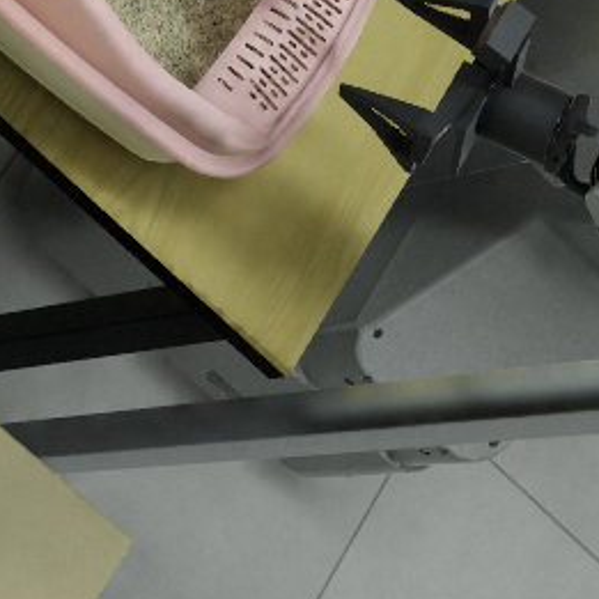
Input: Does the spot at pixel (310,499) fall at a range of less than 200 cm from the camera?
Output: No.
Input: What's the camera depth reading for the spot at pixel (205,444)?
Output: 234 cm.
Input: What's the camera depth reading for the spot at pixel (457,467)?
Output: 327 cm.
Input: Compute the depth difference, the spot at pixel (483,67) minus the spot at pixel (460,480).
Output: -124 cm.
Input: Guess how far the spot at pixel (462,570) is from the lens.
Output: 326 cm.
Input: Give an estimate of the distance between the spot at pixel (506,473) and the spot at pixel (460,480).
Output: 7 cm.
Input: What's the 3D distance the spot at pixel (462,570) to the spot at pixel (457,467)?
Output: 12 cm.
